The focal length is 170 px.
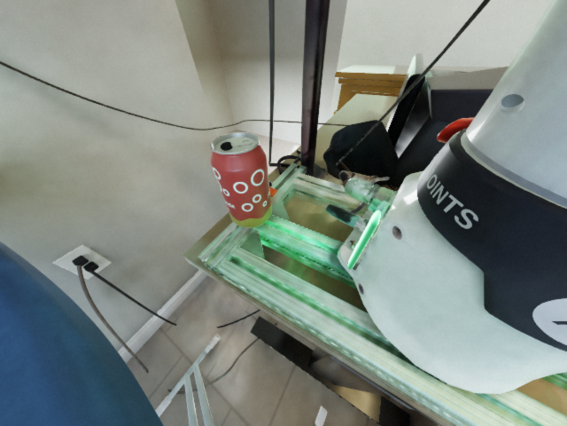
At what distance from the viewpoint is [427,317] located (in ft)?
0.364

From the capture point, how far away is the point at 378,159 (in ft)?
1.114

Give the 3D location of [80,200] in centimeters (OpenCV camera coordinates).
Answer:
(-58.3, -3.7, 47.8)

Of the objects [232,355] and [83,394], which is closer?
[83,394]

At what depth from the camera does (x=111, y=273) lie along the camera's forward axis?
24.09 inches

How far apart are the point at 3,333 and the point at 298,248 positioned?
24.9cm

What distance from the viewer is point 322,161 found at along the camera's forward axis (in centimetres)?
45.4

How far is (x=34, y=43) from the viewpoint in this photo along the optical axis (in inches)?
13.49

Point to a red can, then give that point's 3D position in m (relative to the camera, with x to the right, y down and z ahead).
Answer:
(232, 173), at (-0.053, -0.041, 0.175)

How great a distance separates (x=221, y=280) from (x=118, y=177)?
0.567m

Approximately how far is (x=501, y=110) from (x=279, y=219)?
0.728 feet

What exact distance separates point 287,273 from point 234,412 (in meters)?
0.895

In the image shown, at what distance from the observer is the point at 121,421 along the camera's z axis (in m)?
0.099

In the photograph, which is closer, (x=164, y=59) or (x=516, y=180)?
(x=516, y=180)

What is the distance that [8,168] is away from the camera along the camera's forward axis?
0.368 metres

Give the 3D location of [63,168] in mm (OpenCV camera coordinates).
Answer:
(-570, -116, 432)

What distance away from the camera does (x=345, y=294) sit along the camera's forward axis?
0.715ft

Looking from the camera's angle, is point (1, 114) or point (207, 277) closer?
point (1, 114)
